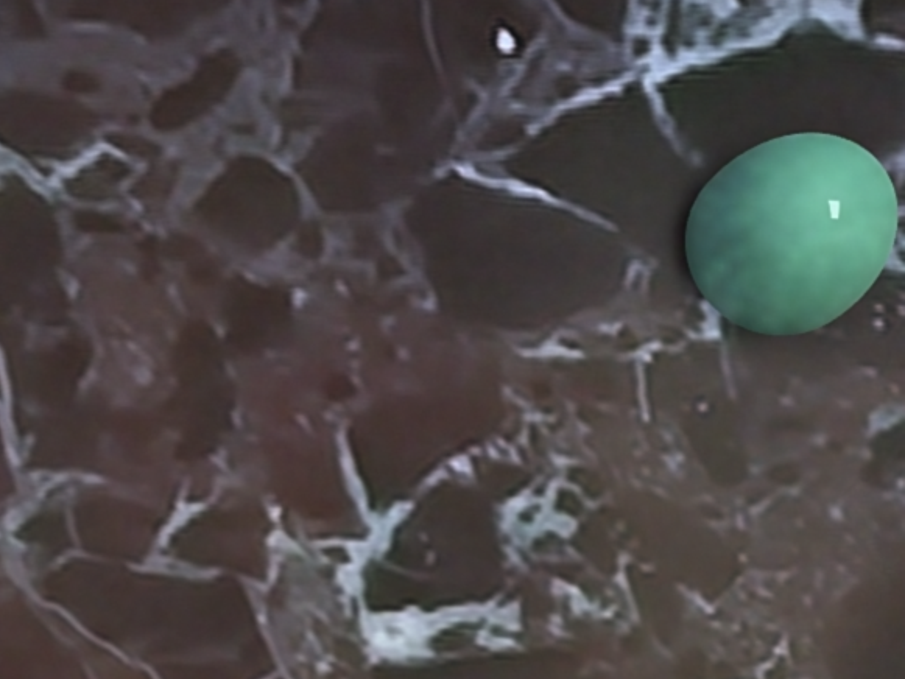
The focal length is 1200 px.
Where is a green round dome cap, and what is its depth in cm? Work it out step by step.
Position in the image: (757, 237)
Edge pixels: (715, 309), (870, 153)
Span in the image = sqrt((870 - 715)^2 + (309 - 153)^2) = 220 px
Actual span ≈ 6.7 cm
Distance = focal length * actual span / span in the image = 1200 * 6.7 / 220 = 36.5 cm
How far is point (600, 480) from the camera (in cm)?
38.3
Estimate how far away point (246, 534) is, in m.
0.383
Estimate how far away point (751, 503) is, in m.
0.382
